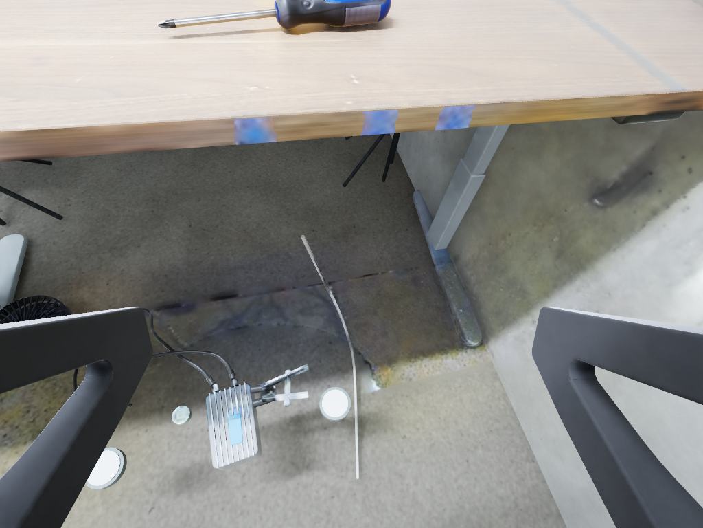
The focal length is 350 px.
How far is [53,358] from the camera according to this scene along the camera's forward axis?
61 millimetres

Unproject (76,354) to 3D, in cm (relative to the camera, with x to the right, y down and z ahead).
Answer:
(-5.2, 1.7, 6.6)

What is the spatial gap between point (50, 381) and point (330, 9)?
1150mm

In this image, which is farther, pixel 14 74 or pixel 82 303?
pixel 82 303

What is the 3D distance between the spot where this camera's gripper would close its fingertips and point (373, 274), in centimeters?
113.8

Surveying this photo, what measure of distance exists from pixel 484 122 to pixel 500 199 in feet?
2.29

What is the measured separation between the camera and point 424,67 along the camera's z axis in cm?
31.5

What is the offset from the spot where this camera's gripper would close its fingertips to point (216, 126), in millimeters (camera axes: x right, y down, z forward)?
(-97, -118, 165)

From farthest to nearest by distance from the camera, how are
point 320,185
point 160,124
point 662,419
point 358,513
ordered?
point 320,185, point 358,513, point 662,419, point 160,124

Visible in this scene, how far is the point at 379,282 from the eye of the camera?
120.9 centimetres

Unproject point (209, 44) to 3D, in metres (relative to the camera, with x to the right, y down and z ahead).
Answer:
(-0.124, -0.192, 0.303)

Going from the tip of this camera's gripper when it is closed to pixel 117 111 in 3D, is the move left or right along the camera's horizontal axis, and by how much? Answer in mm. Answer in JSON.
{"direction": "left", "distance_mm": 162}

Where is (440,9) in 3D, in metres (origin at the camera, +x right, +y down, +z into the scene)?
(0.101, -0.288, 0.392)

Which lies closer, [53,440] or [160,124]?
[53,440]

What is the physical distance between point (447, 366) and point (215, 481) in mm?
698

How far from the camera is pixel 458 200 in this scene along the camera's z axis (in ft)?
3.46

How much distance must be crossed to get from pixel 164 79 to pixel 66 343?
0.27 meters

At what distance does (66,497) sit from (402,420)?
100.3 centimetres

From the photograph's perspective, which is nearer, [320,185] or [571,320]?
[571,320]

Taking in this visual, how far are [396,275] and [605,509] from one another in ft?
2.59

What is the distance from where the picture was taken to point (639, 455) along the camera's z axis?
0.06 m

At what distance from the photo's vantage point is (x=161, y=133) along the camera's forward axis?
0.25 m

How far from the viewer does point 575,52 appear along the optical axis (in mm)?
362

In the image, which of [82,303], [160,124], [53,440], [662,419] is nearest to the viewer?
[53,440]

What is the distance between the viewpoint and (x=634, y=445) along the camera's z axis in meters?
0.07

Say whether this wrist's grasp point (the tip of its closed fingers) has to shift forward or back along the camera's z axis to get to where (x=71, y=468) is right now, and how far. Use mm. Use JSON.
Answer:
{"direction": "back", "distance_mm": 24}

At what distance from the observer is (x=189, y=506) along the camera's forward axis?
0.82 metres
